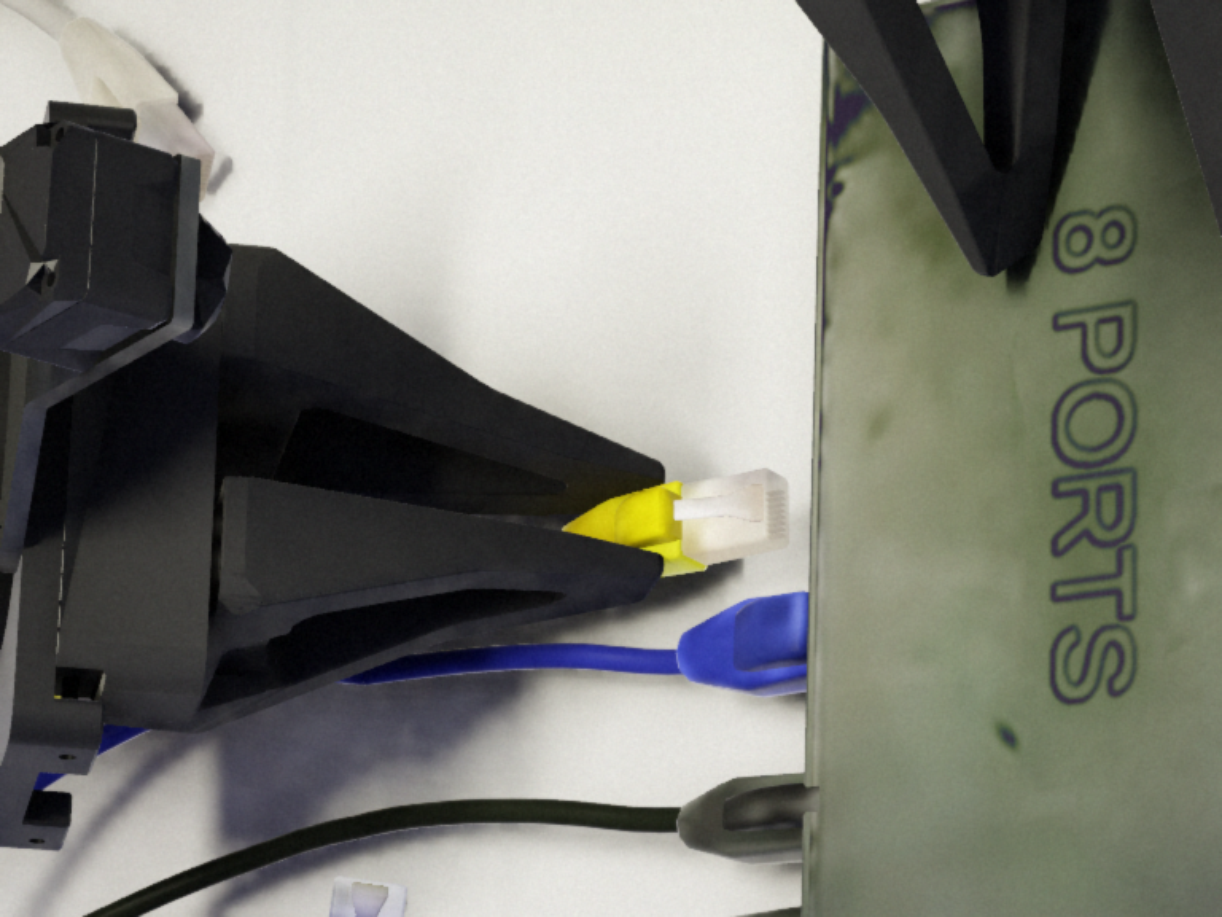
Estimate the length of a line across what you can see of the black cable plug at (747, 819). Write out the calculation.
True size ≈ 1.3 cm
Edge pixels: (745, 776), (751, 864)
Apparent size = √((751 − 745)² + (864 − 776)²) = 88 px
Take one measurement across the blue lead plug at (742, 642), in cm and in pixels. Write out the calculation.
True size ≈ 1.4 cm
Edge pixels: (742, 601), (742, 693)
Apparent size = 693 − 601 = 92 px
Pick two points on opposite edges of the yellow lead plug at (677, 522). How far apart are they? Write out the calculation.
True size ≈ 1.5 cm
Edge pixels: (671, 482), (686, 573)
Apparent size = √((686 − 671)² + (573 − 482)²) = 92 px
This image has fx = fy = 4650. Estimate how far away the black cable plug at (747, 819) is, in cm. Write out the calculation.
Distance = focal length × true size ÷ apparent size = 4650 × 1.3 ÷ 88 = 68.7 cm
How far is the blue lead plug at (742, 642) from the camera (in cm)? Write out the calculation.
Distance = focal length × true size ÷ apparent size = 4650 × 1.4 ÷ 92 = 70.8 cm
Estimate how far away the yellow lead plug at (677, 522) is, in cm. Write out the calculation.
Distance = focal length × true size ÷ apparent size = 4650 × 1.5 ÷ 92 = 75.8 cm
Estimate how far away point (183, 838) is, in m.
0.786
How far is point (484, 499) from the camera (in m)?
0.738
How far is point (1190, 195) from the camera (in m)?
0.685
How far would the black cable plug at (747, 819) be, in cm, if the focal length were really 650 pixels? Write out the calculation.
Distance = focal length × true size ÷ apparent size = 650 × 1.3 ÷ 88 = 9.6 cm
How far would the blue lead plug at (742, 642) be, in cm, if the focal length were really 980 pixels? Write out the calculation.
Distance = focal length × true size ÷ apparent size = 980 × 1.4 ÷ 92 = 14.9 cm
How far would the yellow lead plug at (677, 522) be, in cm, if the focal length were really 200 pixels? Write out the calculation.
Distance = focal length × true size ÷ apparent size = 200 × 1.5 ÷ 92 = 3.3 cm
